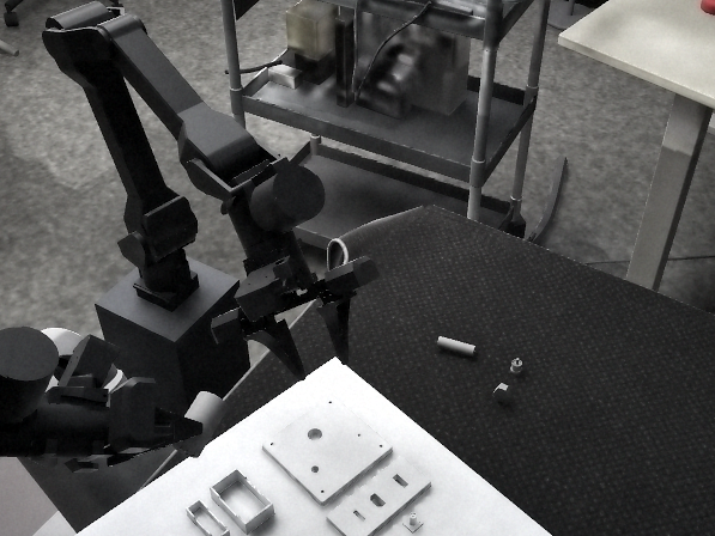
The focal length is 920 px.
Between the cart at (358,183) and pixel (392,357), the object deeper in the scene is the cart at (358,183).
Measured point to point, the cart at (358,183) and the thick cylinder at (204,413) are 1.73 m apart.
The depth of the thick cylinder at (204,413) is 0.92 m.
In camera coordinates, pixel (235,153) has a depth of 0.97 m.
The distance from the camera to pixel (185,308) comes out to 1.28 m.
Relative to pixel (479,238), pixel (429,160) is further back by 0.67 m.
The scene depth at pixel (516,18) is 1.84 m.
